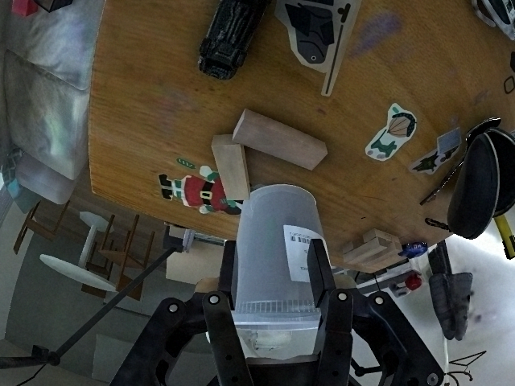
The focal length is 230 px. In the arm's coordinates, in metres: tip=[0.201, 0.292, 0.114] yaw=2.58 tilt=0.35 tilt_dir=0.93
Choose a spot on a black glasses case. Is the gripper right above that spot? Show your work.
Black glasses case: at (484, 167)
Going straight down, the gripper lands at: (271, 147)
Error right in the image ~ 0.190 m
Error up in the image ~ 0.044 m, ignoring height (the point only appears below the landing spot because of the viewpoint)
Image right, in the arm's axes = (cos(yaw), sin(yaw)) = (cos(2.58), sin(2.58)) = (-0.846, 0.533)
Image up, in the arm's axes = (-sin(yaw), cos(yaw)) = (-0.533, -0.846)
Move = error right * image right + error up * image up = 0.190 * (-0.846, 0.533) + 0.044 * (-0.533, -0.846) = (-0.184, 0.064) m
Target = tip + move = (0.201, 0.292) + (-0.184, 0.064) = (0.017, 0.356) m
Distance to move = sqrt((-0.184)**2 + 0.064**2) = 0.195 m
Lined up (within 0.02 m)? 0.195 >= 0.02, so no
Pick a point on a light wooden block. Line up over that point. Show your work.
Light wooden block: at (351, 259)
Going straight down, the gripper lands at: (271, 147)
Error right in the image ~ 0.140 m
Error up in the image ~ -0.200 m
Image right, in the arm's axes = (cos(yaw), sin(yaw)) = (cos(2.58), sin(2.58)) = (-0.846, 0.533)
Image up, in the arm's axes = (-sin(yaw), cos(yaw)) = (-0.533, -0.846)
Move = error right * image right + error up * image up = 0.140 * (-0.846, 0.533) + (-0.200) * (-0.533, -0.846) = (-0.012, 0.244) m
Target = tip + move = (0.201, 0.292) + (-0.012, 0.244) = (0.189, 0.536) m
Distance to move = sqrt((-0.012)**2 + 0.244**2) = 0.244 m
Lined up before the move (within 0.02 m)? 0.244 >= 0.02, so no
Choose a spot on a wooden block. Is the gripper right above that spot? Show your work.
Wooden block: at (234, 174)
Going straight down, the gripper lands at: (271, 147)
Error right in the image ~ -0.034 m
Error up in the image ~ -0.021 m
Image right, in the arm's axes = (cos(yaw), sin(yaw)) = (cos(2.58), sin(2.58)) = (-0.846, 0.533)
Image up, in the arm's axes = (-sin(yaw), cos(yaw)) = (-0.533, -0.846)
Move = error right * image right + error up * image up = -0.034 * (-0.846, 0.533) + (-0.021) * (-0.533, -0.846) = (0.040, 0.000) m
Target = tip + move = (0.201, 0.292) + (0.040, 0.000) = (0.241, 0.292) m
Distance to move = sqrt(0.040**2 + 0.000**2) = 0.040 m
Lined up (within 0.02 m)? 0.040 >= 0.02, so no
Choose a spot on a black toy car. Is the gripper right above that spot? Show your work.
Black toy car: at (236, 14)
Going straight down, the gripper lands at: (271, 147)
Error right in the image ~ -0.024 m
Error up in the image ~ 0.116 m
Image right, in the arm's axes = (cos(yaw), sin(yaw)) = (cos(2.58), sin(2.58)) = (-0.846, 0.533)
Image up, in the arm's axes = (-sin(yaw), cos(yaw)) = (-0.533, -0.846)
Move = error right * image right + error up * image up = -0.024 * (-0.846, 0.533) + 0.116 * (-0.533, -0.846) = (-0.042, -0.111) m
Target = tip + move = (0.201, 0.292) + (-0.042, -0.111) = (0.159, 0.181) m
Distance to move = sqrt((-0.042)**2 + (-0.111)**2) = 0.119 m
Lined up (within 0.02 m)? 0.119 >= 0.02, so no
